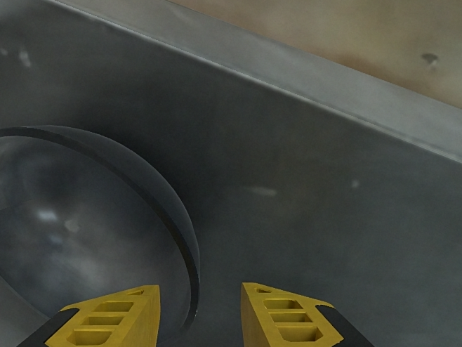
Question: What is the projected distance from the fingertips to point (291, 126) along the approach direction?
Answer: approximately 0.8 cm

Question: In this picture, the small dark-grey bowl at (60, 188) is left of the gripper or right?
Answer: left

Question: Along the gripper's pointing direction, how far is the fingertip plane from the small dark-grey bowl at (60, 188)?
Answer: approximately 5.5 cm

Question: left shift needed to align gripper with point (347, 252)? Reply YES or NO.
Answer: NO

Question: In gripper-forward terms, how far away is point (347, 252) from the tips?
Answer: approximately 1.2 cm

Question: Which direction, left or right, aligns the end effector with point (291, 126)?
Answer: right

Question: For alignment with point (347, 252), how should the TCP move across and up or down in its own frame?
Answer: 5.9 cm to the right; 1.3 cm up

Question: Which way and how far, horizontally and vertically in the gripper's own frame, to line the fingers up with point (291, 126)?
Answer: 3.3 cm to the right; 6.7 cm up

